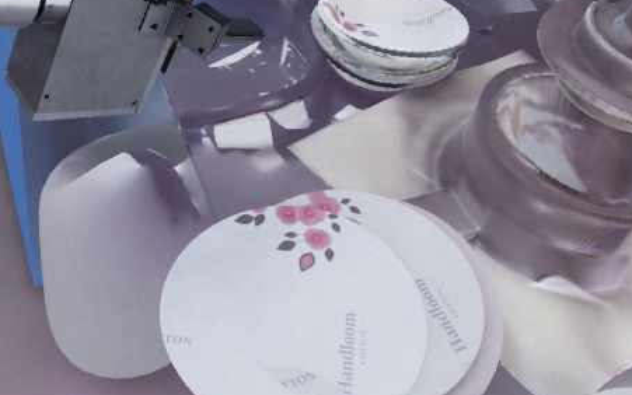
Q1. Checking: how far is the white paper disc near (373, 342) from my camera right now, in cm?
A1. 57.5

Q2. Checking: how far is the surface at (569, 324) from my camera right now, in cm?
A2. 69.4

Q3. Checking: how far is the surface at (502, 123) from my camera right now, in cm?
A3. 71.3

